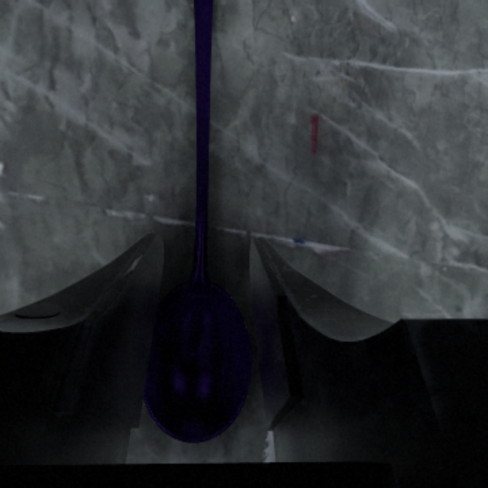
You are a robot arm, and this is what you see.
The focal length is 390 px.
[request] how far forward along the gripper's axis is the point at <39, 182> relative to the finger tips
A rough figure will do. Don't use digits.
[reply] Three centimetres
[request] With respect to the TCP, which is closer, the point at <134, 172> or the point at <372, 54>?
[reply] The point at <134, 172>
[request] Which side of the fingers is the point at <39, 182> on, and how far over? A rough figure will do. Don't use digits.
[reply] Left by seven centimetres
